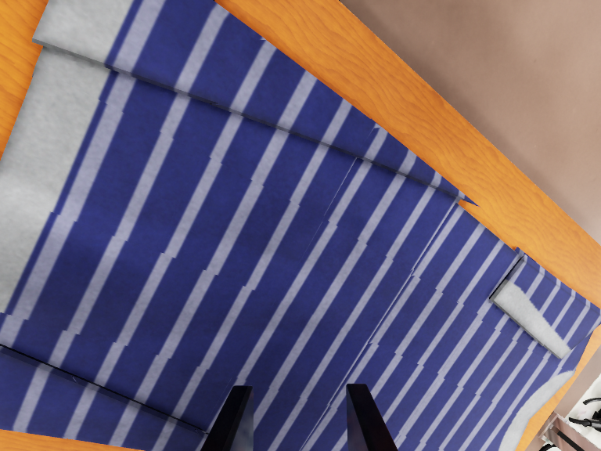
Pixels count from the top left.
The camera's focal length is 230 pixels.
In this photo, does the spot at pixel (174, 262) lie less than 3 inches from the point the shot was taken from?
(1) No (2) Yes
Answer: 1
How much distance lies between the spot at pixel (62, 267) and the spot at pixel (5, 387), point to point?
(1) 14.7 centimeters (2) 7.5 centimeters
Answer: 2
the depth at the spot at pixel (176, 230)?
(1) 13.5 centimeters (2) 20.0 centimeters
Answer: 1
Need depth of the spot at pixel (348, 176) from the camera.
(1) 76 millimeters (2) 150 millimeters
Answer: 2
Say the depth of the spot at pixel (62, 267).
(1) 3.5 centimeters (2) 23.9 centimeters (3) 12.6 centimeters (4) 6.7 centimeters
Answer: 3
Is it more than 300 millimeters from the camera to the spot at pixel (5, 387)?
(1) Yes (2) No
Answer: 2
